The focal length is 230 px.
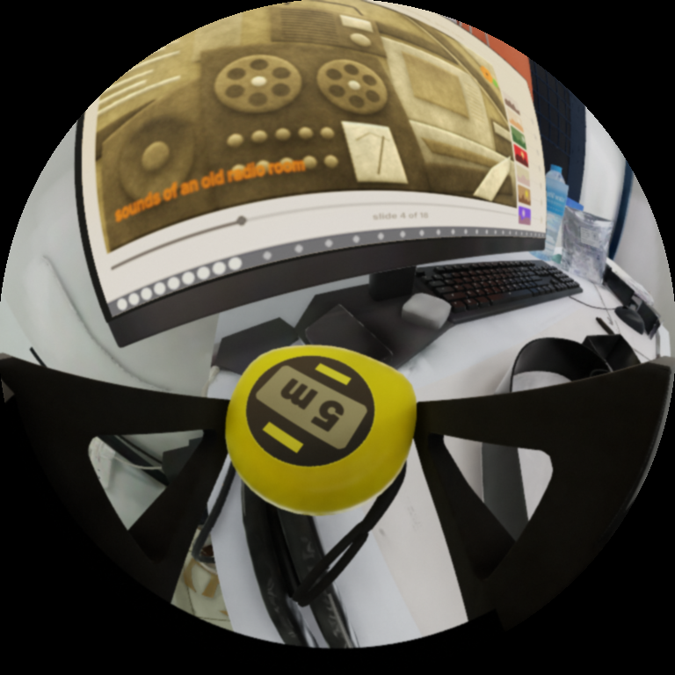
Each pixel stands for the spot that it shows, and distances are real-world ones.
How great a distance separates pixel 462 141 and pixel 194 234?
222 millimetres

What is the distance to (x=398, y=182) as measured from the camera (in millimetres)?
132

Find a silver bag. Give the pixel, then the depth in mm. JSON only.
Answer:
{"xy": [584, 264], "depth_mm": 368}

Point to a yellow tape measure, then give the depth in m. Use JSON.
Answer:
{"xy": [319, 424], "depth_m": 0.065}

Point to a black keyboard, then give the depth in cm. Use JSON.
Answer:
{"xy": [535, 285], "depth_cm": 30.1}

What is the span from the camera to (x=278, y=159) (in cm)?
10.0

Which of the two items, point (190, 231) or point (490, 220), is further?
point (490, 220)

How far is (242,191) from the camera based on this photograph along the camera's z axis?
0.330 ft

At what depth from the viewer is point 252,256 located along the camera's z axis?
4.68 inches

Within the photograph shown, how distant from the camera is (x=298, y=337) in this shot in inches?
10.35

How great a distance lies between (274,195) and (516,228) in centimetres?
27.3

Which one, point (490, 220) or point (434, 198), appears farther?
point (490, 220)

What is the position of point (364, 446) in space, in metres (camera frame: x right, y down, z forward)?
(0.007, 0.031, 0.060)

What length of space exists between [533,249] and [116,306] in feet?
1.491

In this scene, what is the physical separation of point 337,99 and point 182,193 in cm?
10.9

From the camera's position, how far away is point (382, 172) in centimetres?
12.5

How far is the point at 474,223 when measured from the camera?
17.3 centimetres

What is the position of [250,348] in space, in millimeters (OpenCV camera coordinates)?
(-99, 12, 252)

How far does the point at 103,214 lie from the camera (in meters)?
0.068

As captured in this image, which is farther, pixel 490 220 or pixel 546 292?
pixel 546 292
